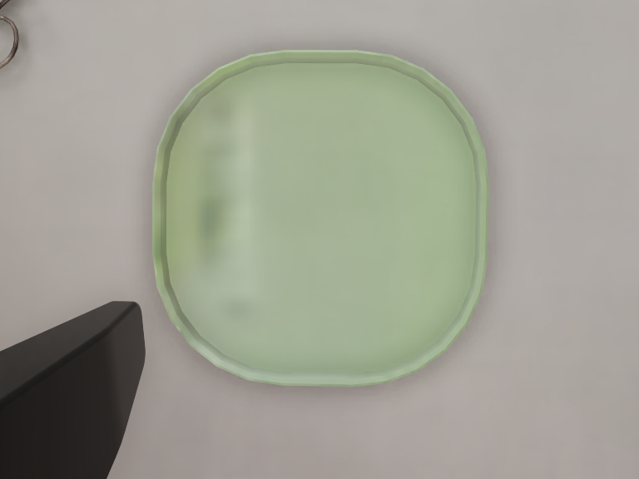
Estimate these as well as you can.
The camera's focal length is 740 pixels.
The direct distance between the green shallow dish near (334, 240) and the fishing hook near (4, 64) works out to 76 millimetres.
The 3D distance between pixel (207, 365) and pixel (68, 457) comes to 66 millimetres.
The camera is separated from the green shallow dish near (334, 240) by 149 millimetres.
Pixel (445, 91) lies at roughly 143 millimetres from the camera.
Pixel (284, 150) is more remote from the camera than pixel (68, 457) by 60 millimetres.
